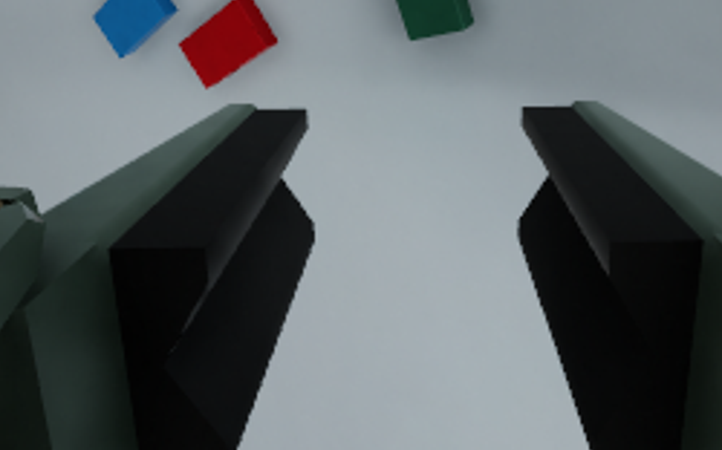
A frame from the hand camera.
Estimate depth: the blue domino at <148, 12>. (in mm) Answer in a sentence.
Looking through the camera, the blue domino at <148, 12> is about 270mm away.

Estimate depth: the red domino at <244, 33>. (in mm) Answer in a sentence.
Looking through the camera, the red domino at <244, 33> is about 243mm away.

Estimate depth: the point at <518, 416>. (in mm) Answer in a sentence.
Looking through the camera, the point at <518, 416> is about 276mm away.

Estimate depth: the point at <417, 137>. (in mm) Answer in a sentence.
Looking through the camera, the point at <417, 137> is about 230mm away.

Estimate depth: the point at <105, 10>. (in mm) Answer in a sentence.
Looking through the camera, the point at <105, 10> is about 286mm away.

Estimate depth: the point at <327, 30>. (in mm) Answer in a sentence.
Looking through the camera, the point at <327, 30> is about 228mm away.

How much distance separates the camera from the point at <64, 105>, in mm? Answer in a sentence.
From where the picture was taken, the point at <64, 105> is about 361mm away.

